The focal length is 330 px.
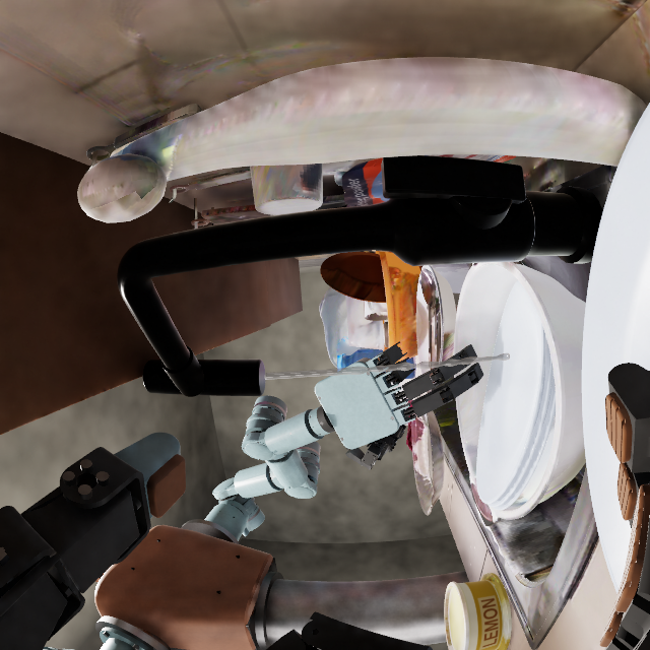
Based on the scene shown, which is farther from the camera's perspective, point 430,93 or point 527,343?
point 527,343

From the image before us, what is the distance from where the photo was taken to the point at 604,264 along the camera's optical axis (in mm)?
125

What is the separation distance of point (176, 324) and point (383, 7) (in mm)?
379

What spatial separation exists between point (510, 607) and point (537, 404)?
9.95 inches

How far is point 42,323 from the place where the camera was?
17.7cm

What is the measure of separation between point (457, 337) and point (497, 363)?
0.067m

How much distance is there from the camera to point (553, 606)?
149mm

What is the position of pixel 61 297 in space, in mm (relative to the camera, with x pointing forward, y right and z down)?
(198, -204, -22)

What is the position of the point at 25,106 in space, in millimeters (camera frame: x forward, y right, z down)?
(108, -182, -133)

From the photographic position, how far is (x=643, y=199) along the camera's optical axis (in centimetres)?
9.0

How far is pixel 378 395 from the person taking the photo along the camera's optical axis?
0.415 meters

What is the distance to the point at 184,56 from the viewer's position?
12.3 centimetres

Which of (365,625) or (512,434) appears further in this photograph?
(365,625)

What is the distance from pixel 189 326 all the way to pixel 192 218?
15.5cm

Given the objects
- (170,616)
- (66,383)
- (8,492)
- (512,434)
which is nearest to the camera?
(66,383)

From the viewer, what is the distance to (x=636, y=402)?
0.052 m

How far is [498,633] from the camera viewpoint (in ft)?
0.686
